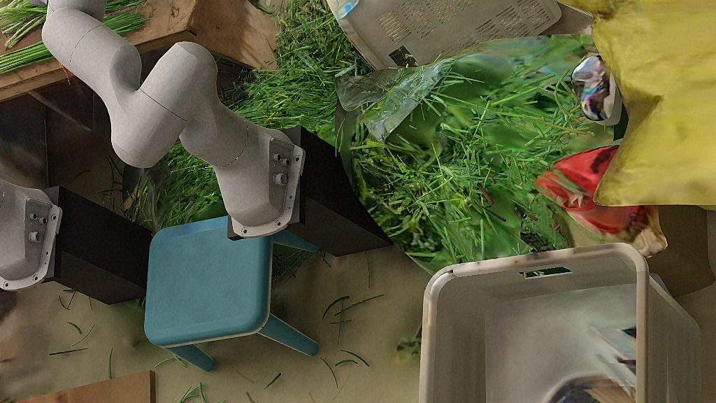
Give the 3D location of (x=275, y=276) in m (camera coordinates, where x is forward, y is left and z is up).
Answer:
(4.641, 0.176, -0.160)

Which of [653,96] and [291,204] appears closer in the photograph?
[653,96]

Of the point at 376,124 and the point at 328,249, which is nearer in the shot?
the point at 376,124

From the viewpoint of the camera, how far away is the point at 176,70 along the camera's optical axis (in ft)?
12.98

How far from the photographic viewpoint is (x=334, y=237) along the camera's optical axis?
4.46 meters

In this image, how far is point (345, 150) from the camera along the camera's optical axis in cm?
429.4

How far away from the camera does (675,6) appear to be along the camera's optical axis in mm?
3963

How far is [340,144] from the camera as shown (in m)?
4.30

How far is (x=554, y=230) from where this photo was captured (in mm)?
4010

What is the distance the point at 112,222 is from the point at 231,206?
59.5 cm

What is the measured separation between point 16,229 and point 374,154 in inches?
31.15

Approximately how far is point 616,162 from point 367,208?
56.5 cm

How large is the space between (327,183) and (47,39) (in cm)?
63.8

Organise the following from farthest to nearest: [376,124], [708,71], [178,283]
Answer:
[178,283], [376,124], [708,71]

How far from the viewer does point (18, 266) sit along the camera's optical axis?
447.9 centimetres

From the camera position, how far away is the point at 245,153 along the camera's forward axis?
13.575 ft

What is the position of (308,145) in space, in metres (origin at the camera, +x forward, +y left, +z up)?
(4.291, 0.098, 0.110)
